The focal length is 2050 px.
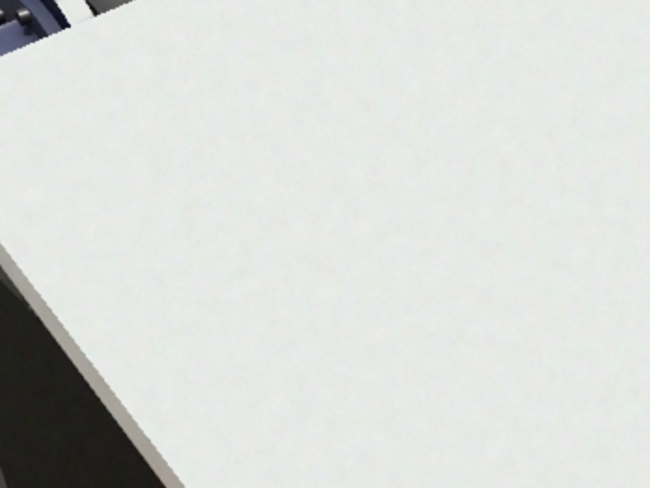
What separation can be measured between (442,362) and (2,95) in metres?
0.177

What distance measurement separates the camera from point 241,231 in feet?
1.859

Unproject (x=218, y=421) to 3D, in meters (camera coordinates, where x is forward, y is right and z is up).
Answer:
(0.516, -0.027, -0.045)

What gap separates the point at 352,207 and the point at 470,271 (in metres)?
0.042

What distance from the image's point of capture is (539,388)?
0.513m

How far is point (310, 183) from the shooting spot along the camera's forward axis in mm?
579

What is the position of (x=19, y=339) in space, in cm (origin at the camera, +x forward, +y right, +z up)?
(60.1, -8.8, -2.8)

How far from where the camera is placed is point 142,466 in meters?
0.556

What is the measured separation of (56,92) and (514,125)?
0.139 meters

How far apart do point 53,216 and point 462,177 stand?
11.5cm

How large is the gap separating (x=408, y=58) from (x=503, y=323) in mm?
116

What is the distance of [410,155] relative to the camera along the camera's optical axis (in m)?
0.583

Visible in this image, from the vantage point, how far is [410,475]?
1.628ft

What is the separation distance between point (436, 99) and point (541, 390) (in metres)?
0.120

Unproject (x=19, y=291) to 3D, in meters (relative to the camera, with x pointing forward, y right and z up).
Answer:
(0.581, -0.085, -0.013)

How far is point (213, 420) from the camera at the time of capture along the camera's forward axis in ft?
1.695

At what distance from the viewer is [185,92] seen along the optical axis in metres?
0.614

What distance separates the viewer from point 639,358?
0.516m
